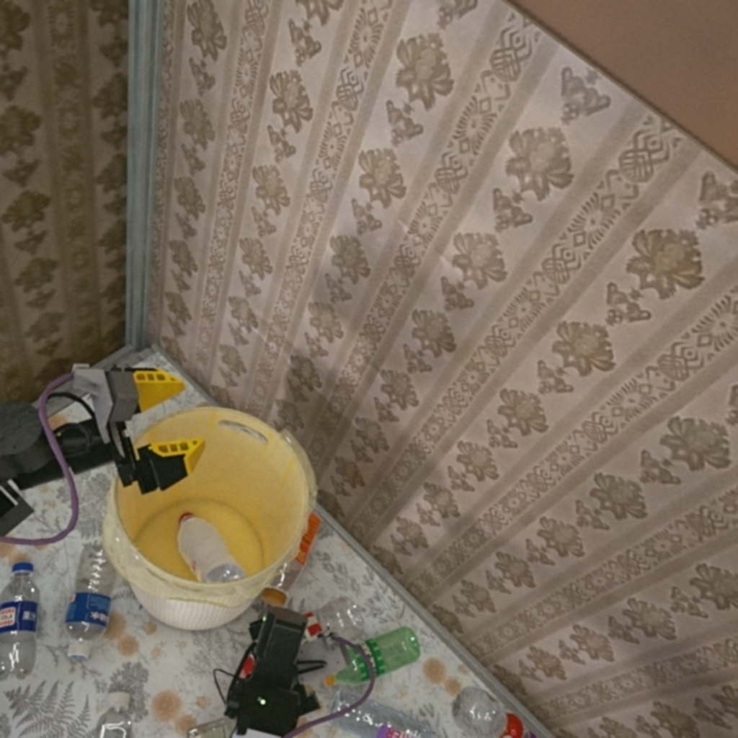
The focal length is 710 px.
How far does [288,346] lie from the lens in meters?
1.081

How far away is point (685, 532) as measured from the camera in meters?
0.758

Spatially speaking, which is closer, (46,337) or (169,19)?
(169,19)

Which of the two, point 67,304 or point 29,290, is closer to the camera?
point 29,290

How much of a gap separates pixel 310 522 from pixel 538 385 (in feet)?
1.876

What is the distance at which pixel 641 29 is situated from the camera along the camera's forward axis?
52.8 centimetres

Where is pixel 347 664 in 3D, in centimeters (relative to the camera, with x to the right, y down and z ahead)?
(-3.2, 42.4, 101.8)

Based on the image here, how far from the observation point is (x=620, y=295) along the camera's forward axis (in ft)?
2.142

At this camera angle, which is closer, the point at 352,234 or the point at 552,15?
the point at 552,15

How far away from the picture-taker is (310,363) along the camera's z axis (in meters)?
1.066

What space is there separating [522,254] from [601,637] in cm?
56.7

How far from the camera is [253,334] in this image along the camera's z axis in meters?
1.132

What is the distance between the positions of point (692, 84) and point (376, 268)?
1.350 ft

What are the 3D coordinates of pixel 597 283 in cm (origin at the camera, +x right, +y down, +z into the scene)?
(21.3, -8.0, 66.3)

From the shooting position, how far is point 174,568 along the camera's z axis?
116.0cm

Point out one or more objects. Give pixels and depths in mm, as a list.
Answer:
- plastic bottle [214,548]: 1046 mm

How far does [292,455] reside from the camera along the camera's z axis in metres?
0.999

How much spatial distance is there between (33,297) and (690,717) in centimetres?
111.1
